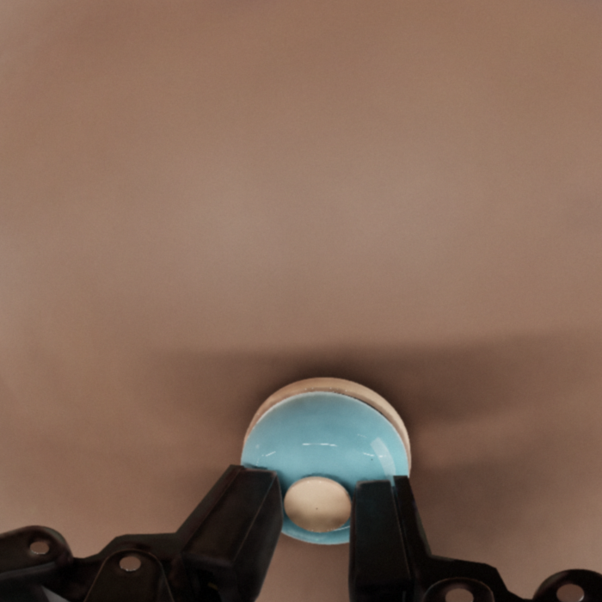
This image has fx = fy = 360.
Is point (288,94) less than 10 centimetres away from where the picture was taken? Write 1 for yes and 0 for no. 0
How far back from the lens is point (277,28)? 14.5 centimetres.
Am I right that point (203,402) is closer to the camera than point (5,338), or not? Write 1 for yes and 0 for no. 1
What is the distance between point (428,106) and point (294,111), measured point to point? 6.1 centimetres.
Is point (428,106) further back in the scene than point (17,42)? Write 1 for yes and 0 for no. 0
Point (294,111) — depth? 14.3 centimetres.
